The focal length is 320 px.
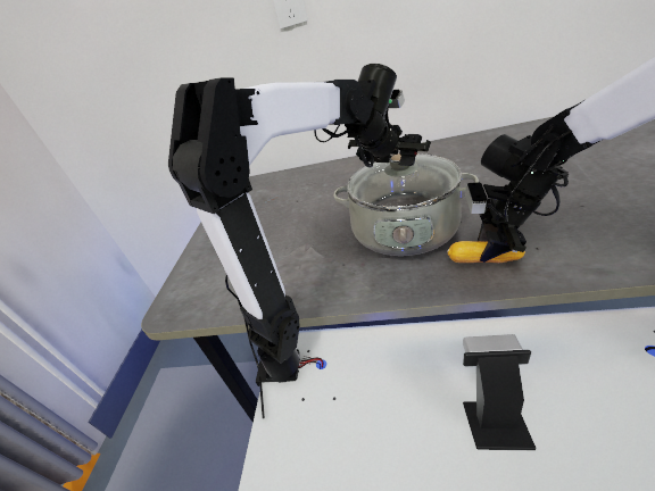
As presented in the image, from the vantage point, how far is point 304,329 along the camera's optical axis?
1584mm

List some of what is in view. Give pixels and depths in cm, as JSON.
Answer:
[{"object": "yellow vegetable", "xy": [463, 251], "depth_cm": 66.6}, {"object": "grey-green pot", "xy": [441, 216], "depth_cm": 66.9}]

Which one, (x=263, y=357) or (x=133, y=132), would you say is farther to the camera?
(x=133, y=132)

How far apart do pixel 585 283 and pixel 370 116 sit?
471 mm

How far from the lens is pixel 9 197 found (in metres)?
1.042

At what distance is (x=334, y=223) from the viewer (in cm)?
90.0

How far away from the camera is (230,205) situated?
36.5 cm

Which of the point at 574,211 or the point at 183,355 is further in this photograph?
the point at 183,355

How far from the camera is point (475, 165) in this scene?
1000 mm

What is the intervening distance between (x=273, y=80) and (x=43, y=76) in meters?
0.824

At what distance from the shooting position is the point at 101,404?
1.264 metres

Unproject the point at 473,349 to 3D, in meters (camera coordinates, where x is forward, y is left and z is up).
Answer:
(0.410, -0.173, -0.126)

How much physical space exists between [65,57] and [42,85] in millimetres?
158

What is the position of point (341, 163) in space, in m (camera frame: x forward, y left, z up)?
(1.208, -0.044, 0.306)

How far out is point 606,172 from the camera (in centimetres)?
85.1

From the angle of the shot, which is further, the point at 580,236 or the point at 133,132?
the point at 133,132

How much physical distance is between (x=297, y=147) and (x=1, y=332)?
3.880ft

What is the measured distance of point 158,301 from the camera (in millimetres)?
771
